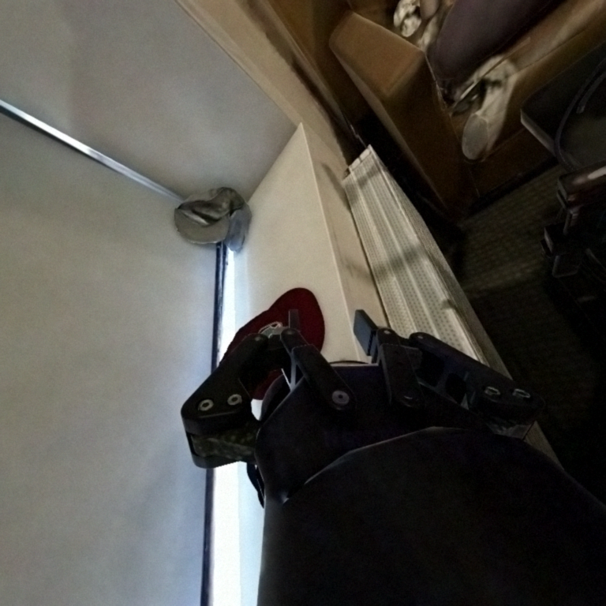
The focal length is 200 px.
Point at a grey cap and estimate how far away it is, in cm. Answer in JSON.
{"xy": [205, 209], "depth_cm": 76.1}
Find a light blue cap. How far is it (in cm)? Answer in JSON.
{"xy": [237, 240], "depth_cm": 70.0}
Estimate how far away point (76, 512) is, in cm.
29.6
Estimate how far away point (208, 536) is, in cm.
36.7
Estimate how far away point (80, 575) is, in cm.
27.5
